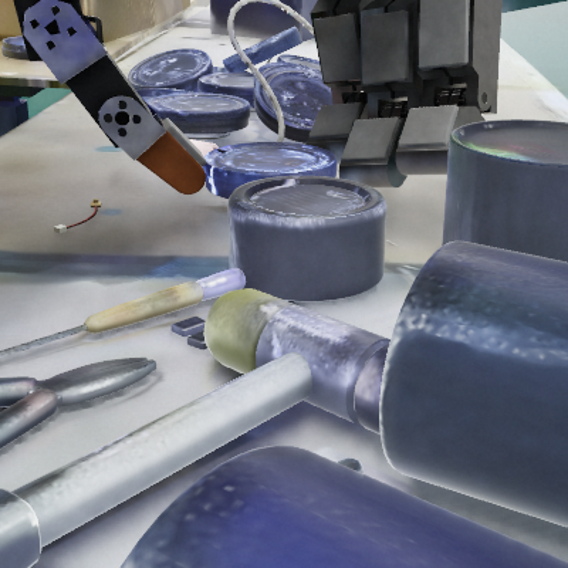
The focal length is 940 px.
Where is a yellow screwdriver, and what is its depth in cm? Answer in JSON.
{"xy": [141, 306], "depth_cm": 33.7}
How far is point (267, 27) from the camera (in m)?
1.057
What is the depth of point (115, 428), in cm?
27.3
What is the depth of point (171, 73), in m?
0.709
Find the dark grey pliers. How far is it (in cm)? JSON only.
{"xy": [19, 394], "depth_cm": 27.7}
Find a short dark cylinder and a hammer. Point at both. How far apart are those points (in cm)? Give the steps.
Short dark cylinder: at (297, 229), depth: about 35.2 cm
Hammer: at (347, 385), depth: about 26.7 cm
Gap in the image plane: about 5.4 cm
Depth gap = 35.2 - 26.7 = 8.5 cm
Total distance = sqrt(gap in the image plane^2 + depth gap^2) = sqrt(5.4^2 + 8.5^2) = 10.1 cm
